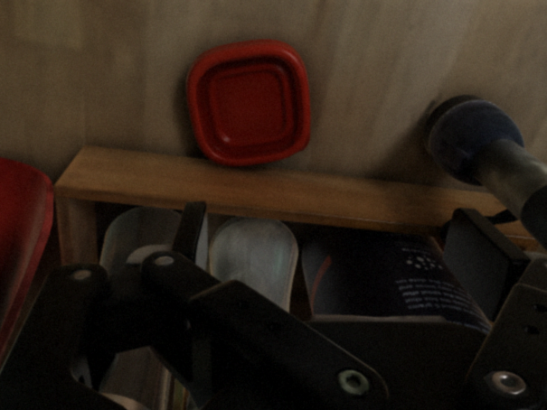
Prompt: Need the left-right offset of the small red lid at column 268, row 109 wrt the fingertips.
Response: left by 1.5cm

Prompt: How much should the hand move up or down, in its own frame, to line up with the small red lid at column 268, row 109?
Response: up by 2.0cm

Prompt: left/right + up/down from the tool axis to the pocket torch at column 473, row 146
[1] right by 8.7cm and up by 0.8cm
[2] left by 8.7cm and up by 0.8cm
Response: 1

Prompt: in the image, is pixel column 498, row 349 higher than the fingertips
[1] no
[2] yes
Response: 1

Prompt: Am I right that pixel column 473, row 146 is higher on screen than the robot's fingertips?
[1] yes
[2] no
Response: 1

